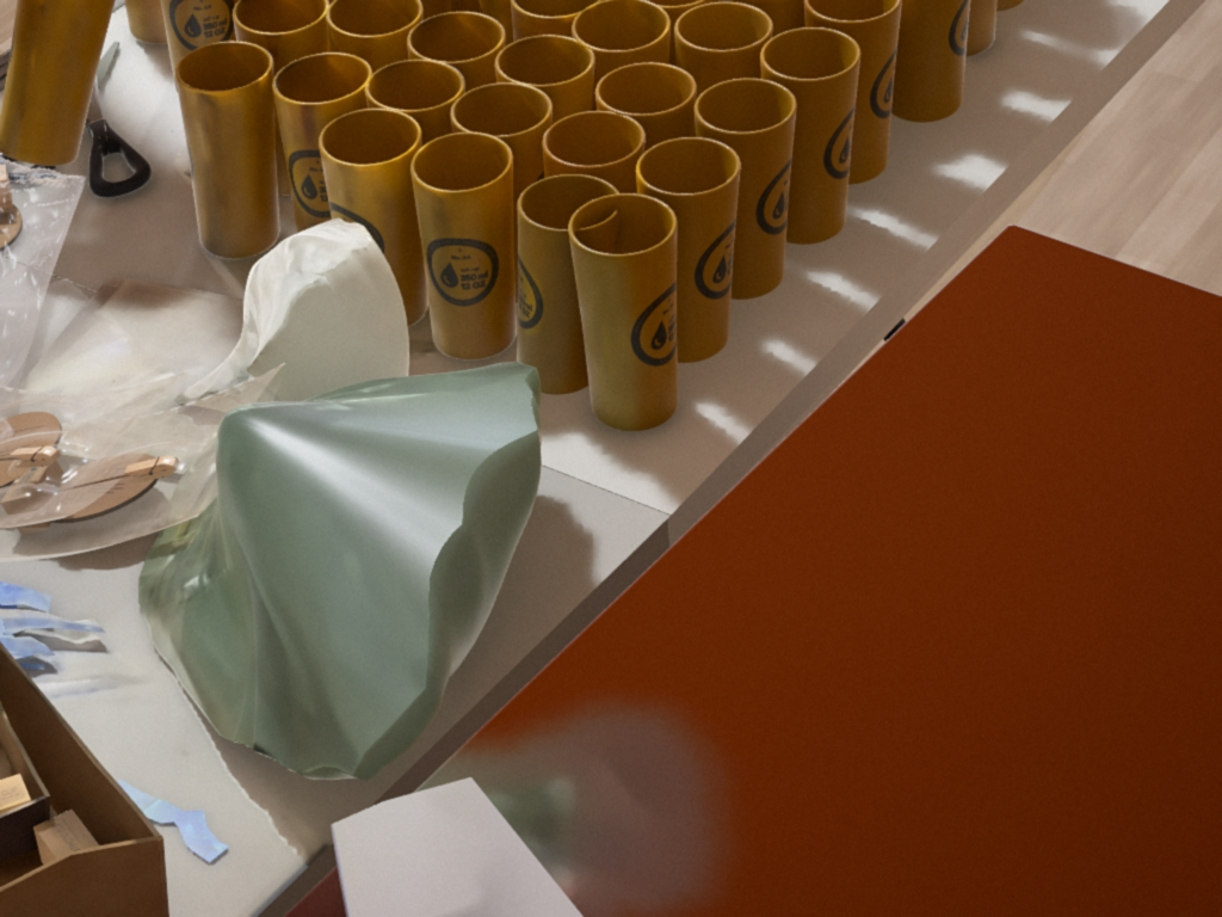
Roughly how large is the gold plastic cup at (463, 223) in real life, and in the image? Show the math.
True size ≈ 14.9 cm
Opposite edges: (461, 132), (466, 360)
Size in the image = √((466 − 461)² + (360 − 132)²) = 228 px
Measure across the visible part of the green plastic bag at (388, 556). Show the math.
True size ≈ 18.5 cm
Opposite edges: (216, 470), (491, 608)
Size in the image = √((491 − 216)² + (608 − 470)²) = 308 px
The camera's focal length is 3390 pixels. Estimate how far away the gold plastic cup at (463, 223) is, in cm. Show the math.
Distance from the camera = focal length × true size ÷ size in the image = 3390 × 14.9 ÷ 228 = 221.5 cm
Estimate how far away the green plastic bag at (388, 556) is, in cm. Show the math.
Distance from the camera = focal length × true size ÷ size in the image = 3390 × 18.5 ÷ 308 = 203.6 cm
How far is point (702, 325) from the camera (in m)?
2.175
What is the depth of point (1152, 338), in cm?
208.4
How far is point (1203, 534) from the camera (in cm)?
193.8
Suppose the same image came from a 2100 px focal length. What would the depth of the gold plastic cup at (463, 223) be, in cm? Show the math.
Distance from the camera = focal length × true size ÷ size in the image = 2100 × 14.9 ÷ 228 = 137.2 cm
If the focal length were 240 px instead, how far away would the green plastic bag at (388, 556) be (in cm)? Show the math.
Distance from the camera = focal length × true size ÷ size in the image = 240 × 18.5 ÷ 308 = 14.4 cm
